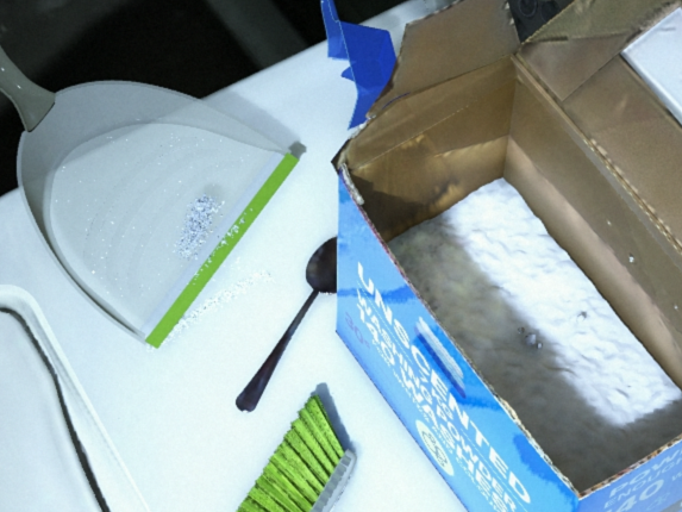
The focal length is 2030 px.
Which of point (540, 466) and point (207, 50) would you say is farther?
point (207, 50)

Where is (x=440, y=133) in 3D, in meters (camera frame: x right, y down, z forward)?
(0.071, -0.087, 1.451)

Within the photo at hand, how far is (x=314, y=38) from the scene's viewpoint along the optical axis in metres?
2.832

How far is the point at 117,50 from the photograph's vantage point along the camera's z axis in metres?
2.834

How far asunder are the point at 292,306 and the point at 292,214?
0.280 ft

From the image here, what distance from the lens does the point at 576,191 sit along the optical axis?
1.468 meters

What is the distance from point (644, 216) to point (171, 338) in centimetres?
43.3

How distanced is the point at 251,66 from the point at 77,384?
49.73 inches

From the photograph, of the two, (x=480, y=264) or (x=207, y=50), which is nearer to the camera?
(x=480, y=264)

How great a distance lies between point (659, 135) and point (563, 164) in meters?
0.105

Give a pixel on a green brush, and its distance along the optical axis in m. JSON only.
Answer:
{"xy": [311, 464], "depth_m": 1.537}

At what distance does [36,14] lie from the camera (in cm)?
286.2

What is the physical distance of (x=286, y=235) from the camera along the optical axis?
1.671m

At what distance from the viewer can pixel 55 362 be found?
5.383ft

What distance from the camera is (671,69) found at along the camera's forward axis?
138.6cm

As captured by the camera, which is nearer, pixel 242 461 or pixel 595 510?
pixel 595 510

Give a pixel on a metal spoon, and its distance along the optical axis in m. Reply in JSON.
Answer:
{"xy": [320, 260], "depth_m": 1.655}

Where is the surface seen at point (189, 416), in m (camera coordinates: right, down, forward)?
(-0.119, 0.126, 1.593)

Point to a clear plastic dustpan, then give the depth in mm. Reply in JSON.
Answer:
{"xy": [155, 237], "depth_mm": 1628}

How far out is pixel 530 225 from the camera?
1.554 m
